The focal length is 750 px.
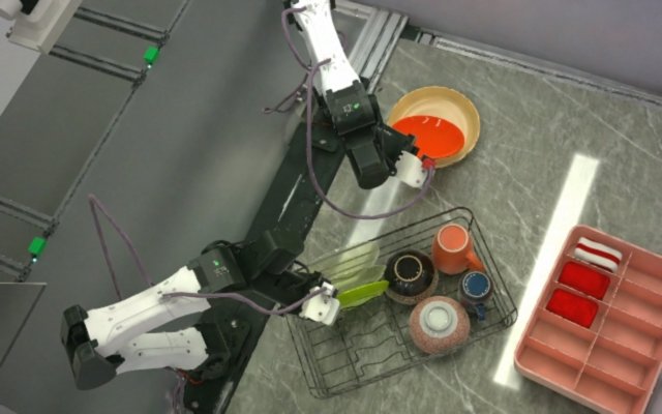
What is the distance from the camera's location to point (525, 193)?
5.128 ft

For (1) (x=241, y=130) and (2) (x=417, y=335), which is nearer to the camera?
(2) (x=417, y=335)

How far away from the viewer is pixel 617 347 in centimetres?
137.4

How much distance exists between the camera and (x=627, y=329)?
1421mm

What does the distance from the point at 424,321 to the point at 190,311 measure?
1.535 feet

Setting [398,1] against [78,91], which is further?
[78,91]

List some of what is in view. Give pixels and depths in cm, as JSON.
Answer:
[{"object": "black wire dish rack", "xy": [365, 383], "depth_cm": 137.8}, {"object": "orange mug", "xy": [451, 243], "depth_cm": 140.9}, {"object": "red folded cloth", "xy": [579, 312], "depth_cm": 138.5}, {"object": "dark blue mug", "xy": [474, 292], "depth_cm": 139.5}]

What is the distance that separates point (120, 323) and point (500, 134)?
90.6cm

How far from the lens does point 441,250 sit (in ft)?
4.640

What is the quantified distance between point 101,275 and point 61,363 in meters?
0.199

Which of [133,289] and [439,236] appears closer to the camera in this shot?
[439,236]

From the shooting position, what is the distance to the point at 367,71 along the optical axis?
173.5cm

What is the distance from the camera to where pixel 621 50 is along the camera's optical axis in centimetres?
156.0

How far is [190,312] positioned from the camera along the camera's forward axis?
3.830ft

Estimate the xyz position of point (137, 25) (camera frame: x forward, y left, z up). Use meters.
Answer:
(1.863, 0.480, 0.449)

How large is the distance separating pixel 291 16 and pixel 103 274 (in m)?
0.708

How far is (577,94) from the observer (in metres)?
1.634

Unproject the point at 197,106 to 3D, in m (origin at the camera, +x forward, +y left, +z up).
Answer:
(1.768, 0.314, 0.237)
